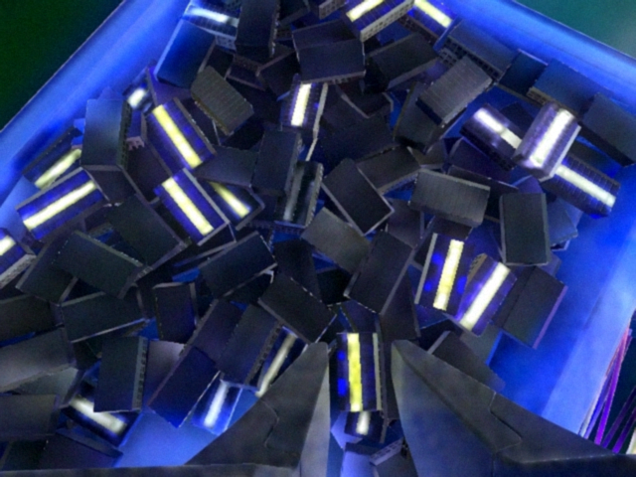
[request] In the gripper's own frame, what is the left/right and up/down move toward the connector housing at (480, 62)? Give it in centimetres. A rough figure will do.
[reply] right 4 cm, up 8 cm
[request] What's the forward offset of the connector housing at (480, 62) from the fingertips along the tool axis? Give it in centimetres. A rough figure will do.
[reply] 4 cm
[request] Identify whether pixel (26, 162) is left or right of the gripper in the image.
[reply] left
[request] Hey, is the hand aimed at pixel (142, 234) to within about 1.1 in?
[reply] no
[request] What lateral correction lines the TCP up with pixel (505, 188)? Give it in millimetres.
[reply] right 47 mm
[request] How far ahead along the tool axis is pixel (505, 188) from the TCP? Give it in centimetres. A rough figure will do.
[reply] 3 cm
